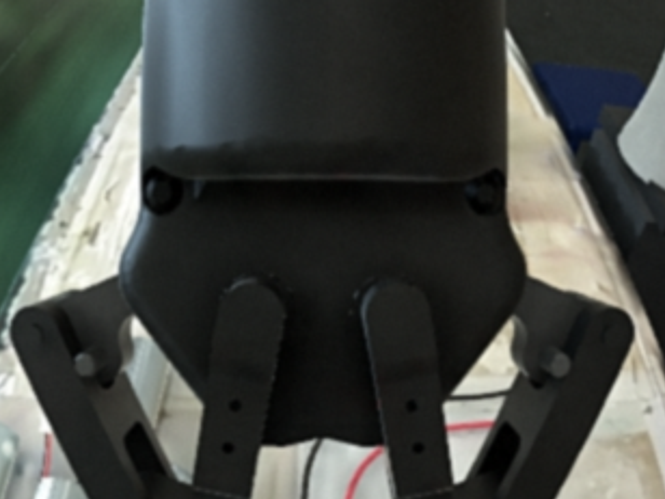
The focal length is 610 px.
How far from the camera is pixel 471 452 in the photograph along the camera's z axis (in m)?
0.321

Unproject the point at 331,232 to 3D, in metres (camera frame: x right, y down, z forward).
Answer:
(0.000, -0.003, 0.115)

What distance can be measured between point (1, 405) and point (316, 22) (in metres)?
0.344

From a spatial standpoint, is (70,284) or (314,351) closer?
(314,351)

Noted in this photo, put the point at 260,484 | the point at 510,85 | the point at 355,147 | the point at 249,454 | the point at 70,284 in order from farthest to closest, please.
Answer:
the point at 510,85 → the point at 70,284 → the point at 260,484 → the point at 249,454 → the point at 355,147

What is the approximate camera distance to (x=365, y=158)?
0.089 meters

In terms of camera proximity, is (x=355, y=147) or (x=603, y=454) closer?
(x=355, y=147)

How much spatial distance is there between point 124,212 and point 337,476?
10.57 inches

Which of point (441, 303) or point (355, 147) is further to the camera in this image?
point (441, 303)

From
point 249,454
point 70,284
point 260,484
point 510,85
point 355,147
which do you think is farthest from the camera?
point 510,85

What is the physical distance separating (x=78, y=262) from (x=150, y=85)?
1.159 feet

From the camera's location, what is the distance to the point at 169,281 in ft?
0.377

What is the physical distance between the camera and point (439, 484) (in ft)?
0.373

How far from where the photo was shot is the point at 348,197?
114 millimetres

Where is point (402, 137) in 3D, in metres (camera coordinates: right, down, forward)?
(0.010, -0.017, 0.089)

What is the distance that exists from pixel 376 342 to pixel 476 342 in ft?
0.075

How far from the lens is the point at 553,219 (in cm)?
46.4

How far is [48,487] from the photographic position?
26.4cm

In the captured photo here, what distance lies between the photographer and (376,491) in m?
0.305

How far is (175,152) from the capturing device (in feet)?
0.316

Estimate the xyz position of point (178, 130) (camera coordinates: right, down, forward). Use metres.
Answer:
(-0.025, -0.019, 0.095)

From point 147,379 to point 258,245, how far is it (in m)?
0.232
